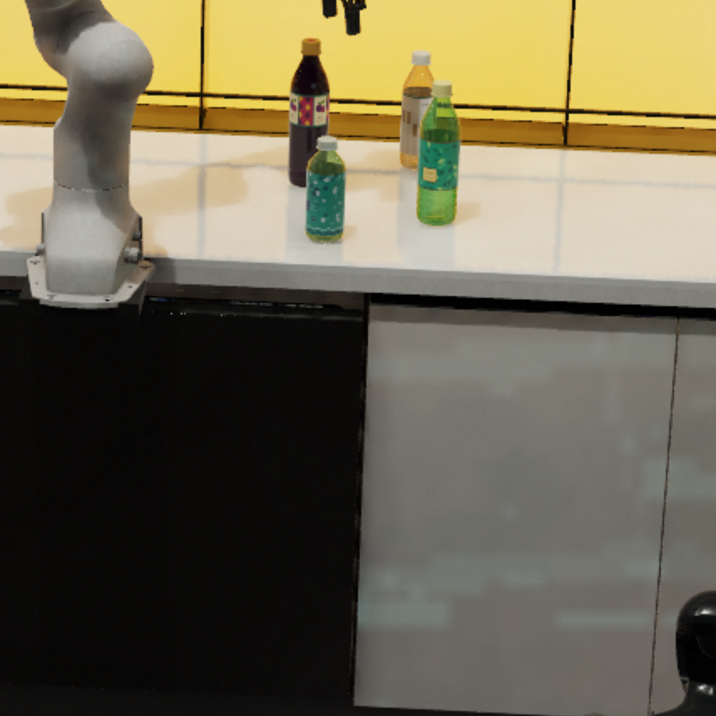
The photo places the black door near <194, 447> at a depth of 443 cm.
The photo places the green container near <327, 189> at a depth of 438 cm.
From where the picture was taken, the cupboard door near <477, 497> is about 446 cm away.
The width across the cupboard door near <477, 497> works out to 45 cm.
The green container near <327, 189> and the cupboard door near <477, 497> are 52 cm apart.
